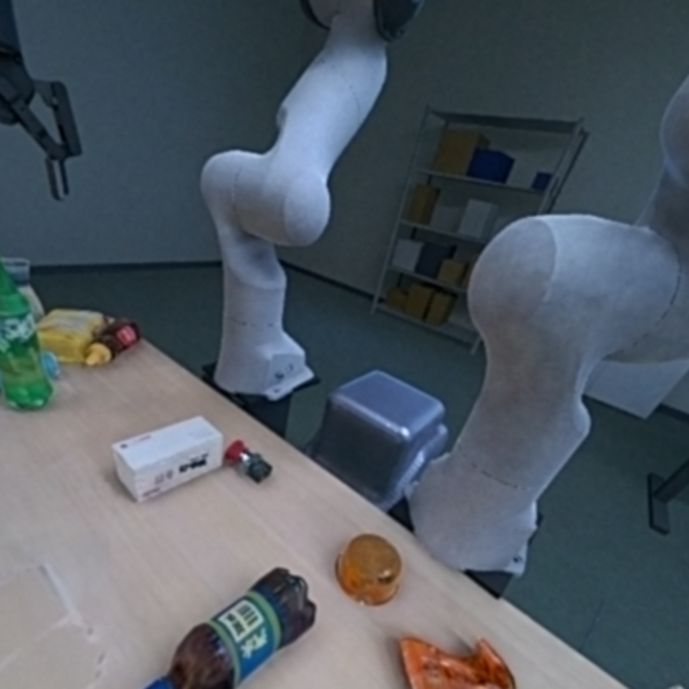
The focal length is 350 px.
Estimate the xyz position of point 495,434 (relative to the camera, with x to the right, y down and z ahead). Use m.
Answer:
(0.155, 0.111, 0.375)

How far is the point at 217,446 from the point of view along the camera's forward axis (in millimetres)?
465

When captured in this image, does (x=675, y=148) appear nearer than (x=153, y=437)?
Yes

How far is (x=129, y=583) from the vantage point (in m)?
0.29

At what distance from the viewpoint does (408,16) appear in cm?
63.4

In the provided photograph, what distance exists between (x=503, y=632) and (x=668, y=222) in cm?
42.3

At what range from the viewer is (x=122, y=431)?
50.3cm

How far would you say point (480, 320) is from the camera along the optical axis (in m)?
0.33

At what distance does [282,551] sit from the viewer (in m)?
0.37

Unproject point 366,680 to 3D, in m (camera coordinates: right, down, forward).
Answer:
(0.019, 0.326, 0.261)

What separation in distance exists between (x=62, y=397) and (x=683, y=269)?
793 millimetres

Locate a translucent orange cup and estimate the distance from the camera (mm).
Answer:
(356, 574), 333 mm

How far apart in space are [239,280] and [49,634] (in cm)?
53.0

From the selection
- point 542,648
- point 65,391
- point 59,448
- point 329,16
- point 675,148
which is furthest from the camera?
point 329,16

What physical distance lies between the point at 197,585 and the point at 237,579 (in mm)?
43

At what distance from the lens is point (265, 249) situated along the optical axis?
67.9cm

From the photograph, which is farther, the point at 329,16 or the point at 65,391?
the point at 329,16

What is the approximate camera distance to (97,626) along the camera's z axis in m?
0.25
